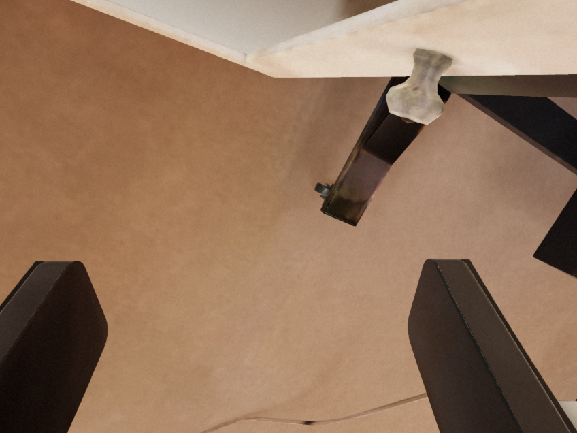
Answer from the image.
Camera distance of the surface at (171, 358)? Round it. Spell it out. Eighty-three centimetres.
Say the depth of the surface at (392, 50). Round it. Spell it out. Twenty centimetres.
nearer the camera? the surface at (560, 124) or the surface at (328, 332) The surface at (560, 124).
